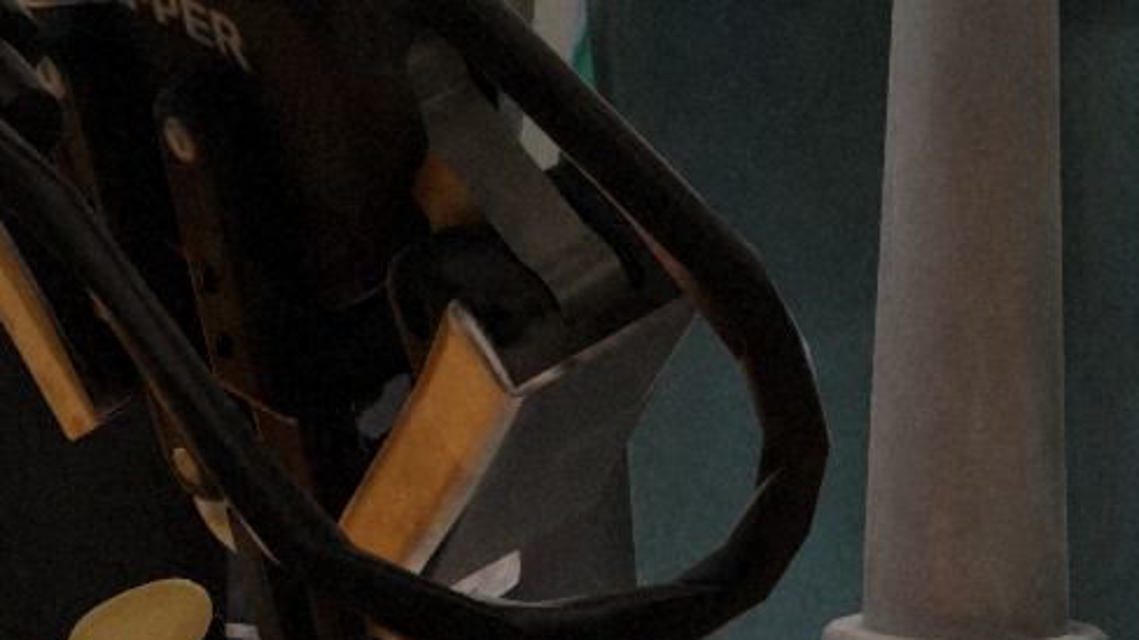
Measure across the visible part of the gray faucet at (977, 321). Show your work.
Actual span ~ 2.3 cm
Endpoints: (875, 321), (1061, 321)
Apparent span = 1061 - 875 = 186 px
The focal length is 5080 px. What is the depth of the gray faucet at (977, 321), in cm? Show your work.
Distance = focal length * actual span / apparent span = 5080 * 2.3 / 186 = 62.8 cm
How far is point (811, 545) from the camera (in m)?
0.686
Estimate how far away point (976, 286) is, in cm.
61.9
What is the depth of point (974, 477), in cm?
62.2
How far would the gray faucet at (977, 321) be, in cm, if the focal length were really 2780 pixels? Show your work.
Distance = focal length * actual span / apparent span = 2780 * 2.3 / 186 = 34.4 cm
